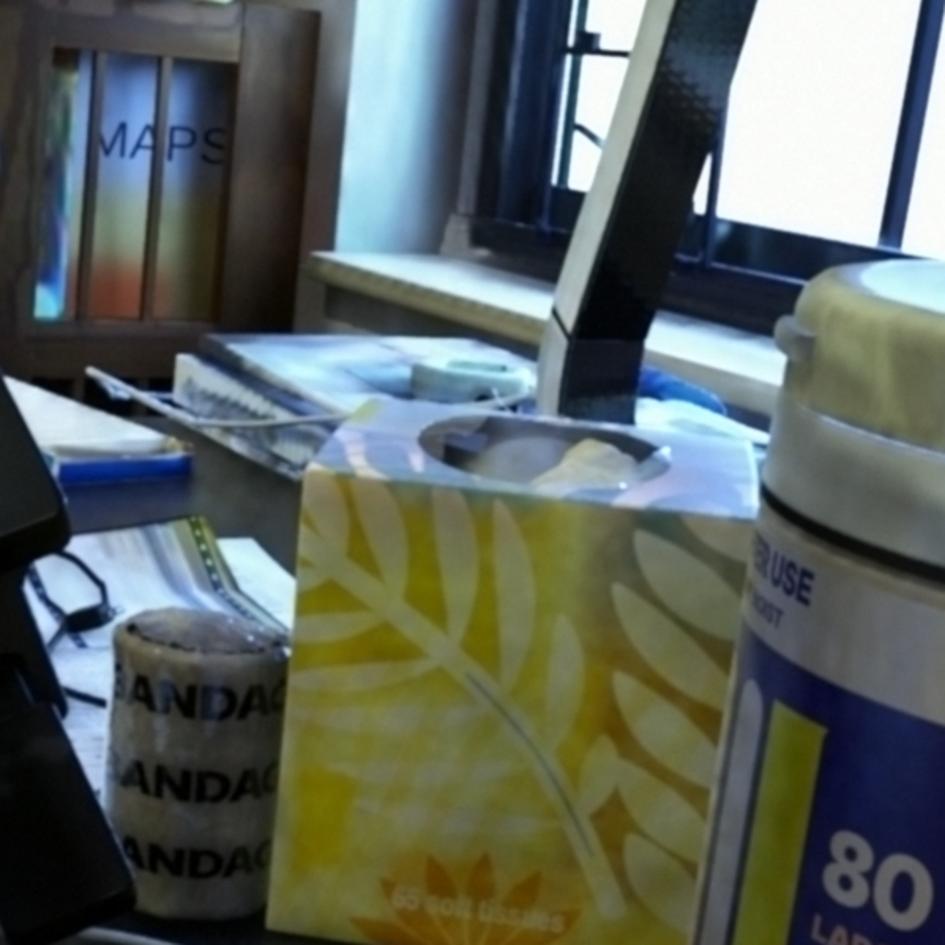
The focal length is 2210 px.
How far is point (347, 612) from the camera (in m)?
0.565
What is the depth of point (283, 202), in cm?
186.9
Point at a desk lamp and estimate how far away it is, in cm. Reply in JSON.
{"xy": [586, 319], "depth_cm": 90.3}
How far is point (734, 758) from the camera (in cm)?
29.7
